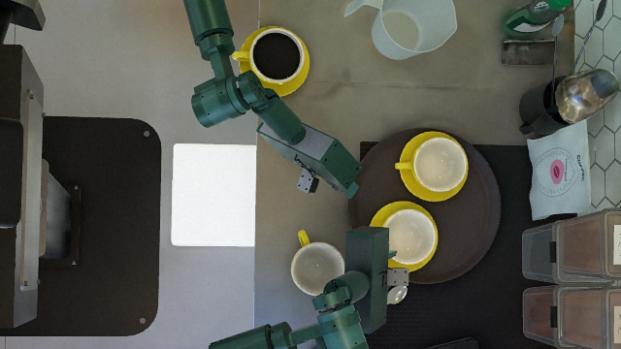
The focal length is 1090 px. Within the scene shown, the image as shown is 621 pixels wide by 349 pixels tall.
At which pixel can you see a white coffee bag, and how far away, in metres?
(563, 152), 1.868 metres

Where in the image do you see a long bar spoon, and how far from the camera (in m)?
(559, 26), 1.767 m

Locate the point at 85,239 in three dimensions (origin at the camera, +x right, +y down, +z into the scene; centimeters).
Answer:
(-47.6, 13.9, 231.1)

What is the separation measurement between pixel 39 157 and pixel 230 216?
730 millimetres

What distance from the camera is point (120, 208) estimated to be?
2.328 m

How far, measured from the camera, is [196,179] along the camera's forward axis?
2117mm

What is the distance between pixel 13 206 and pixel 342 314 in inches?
21.71

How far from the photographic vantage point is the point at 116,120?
7.689 feet

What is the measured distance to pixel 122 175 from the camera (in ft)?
7.661

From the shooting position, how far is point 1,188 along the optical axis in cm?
104.9

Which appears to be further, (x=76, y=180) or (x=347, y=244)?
(x=76, y=180)

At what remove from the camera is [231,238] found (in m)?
2.117

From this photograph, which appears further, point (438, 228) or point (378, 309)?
point (438, 228)

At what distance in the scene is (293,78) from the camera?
6.325 ft

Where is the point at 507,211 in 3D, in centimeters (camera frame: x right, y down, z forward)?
(35.8, 6.8, 197.7)

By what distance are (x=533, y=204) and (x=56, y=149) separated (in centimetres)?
101.0

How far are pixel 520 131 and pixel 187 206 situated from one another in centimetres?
64.9

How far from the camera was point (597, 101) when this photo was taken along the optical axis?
186.6 cm

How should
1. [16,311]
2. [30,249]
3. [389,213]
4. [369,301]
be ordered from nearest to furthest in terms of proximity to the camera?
[16,311] < [30,249] < [369,301] < [389,213]
